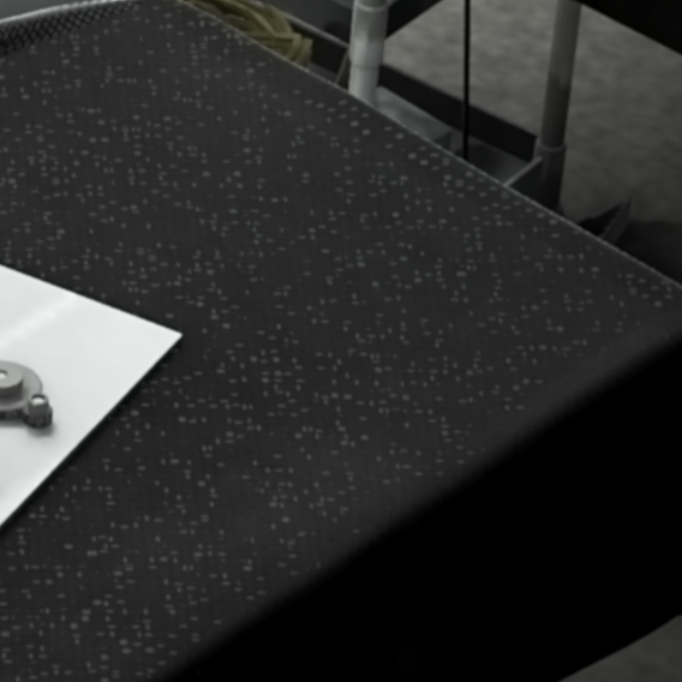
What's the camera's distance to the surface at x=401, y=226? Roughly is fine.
4.6 m

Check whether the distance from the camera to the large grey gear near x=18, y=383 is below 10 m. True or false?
true

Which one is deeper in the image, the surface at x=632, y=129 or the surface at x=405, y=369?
the surface at x=632, y=129

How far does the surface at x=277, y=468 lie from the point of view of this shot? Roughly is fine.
4.3 m

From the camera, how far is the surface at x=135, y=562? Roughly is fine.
4.2 m

